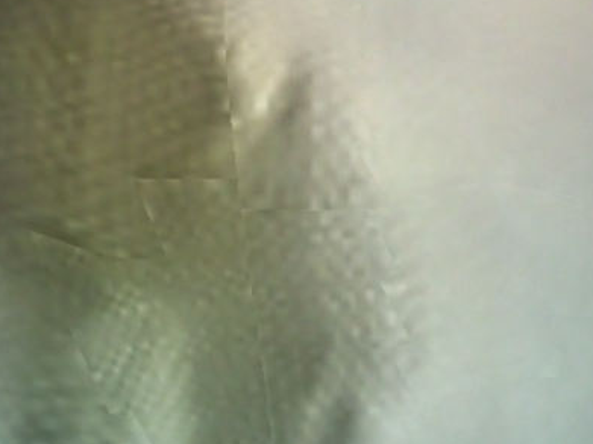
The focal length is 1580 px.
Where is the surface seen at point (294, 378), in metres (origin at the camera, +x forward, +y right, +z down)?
(0.099, 0.000, 0.010)

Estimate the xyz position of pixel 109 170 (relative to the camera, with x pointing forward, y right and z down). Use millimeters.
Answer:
(95, -11, -3)

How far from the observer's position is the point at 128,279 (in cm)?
9.7

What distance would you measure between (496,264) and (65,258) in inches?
1.02

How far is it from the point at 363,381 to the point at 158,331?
13mm

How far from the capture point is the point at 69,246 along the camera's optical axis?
9.6 cm

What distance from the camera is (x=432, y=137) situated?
9.3cm

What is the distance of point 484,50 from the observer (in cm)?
9.3

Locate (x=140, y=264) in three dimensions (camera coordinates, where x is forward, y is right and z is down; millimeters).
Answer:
(96, -9, 3)

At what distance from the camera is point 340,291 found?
0.096 metres

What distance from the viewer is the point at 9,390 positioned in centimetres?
9.7

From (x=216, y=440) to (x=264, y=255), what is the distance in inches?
0.52

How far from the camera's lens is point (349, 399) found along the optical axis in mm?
100

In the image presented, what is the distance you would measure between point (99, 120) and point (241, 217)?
10 mm

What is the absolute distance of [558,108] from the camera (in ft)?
0.308

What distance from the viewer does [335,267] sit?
9.6cm
